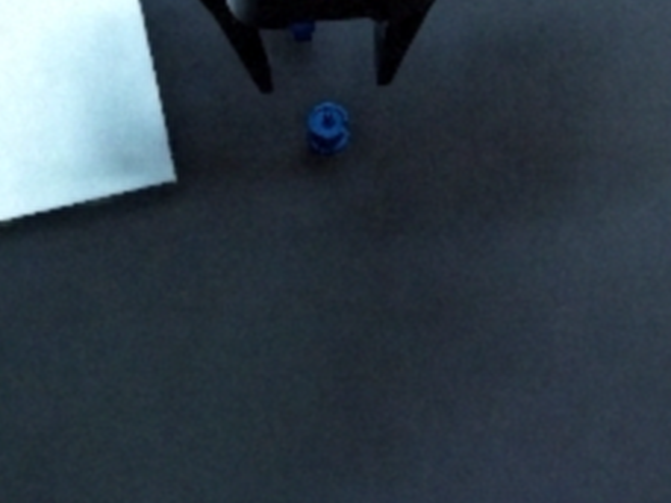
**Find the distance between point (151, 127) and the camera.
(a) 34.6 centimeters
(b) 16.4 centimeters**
(a)

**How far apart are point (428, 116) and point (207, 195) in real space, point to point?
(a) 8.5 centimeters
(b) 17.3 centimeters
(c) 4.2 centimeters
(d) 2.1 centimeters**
(a)

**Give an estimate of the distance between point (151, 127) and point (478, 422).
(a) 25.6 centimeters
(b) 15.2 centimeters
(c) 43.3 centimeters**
(b)

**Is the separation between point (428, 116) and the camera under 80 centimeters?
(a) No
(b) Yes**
(b)

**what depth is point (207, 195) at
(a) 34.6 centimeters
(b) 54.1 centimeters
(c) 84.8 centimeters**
(a)

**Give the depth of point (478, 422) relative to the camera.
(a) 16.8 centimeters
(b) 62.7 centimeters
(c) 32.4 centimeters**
(c)

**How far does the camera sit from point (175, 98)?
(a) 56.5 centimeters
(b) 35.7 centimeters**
(b)

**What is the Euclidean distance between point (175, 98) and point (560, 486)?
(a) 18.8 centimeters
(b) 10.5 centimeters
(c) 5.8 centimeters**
(a)

